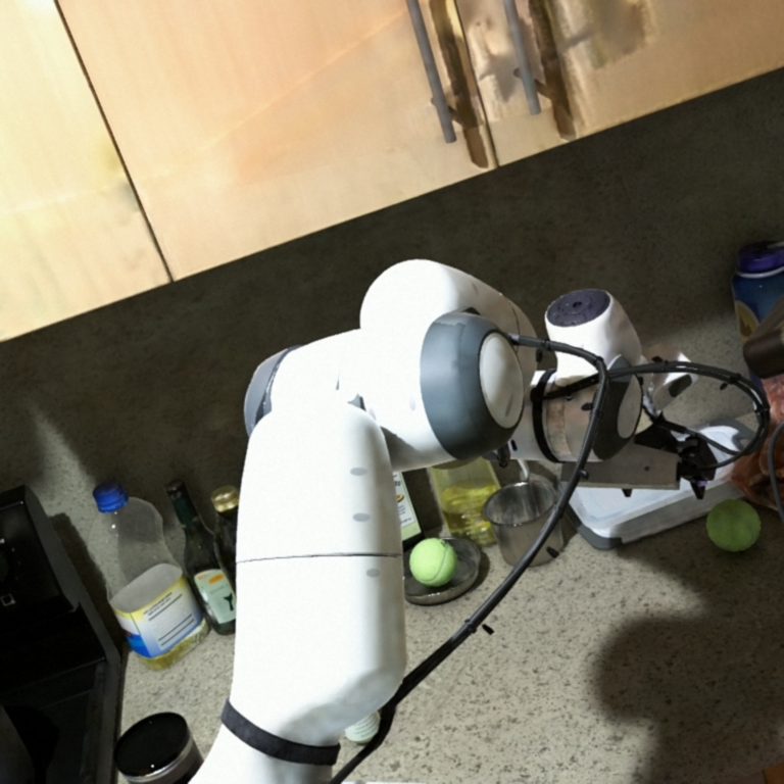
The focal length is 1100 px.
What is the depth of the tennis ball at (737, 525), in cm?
134.4
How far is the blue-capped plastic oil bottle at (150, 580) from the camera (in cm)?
150.4
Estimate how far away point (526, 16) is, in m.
1.108
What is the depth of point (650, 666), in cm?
128.3
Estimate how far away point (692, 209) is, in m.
1.548
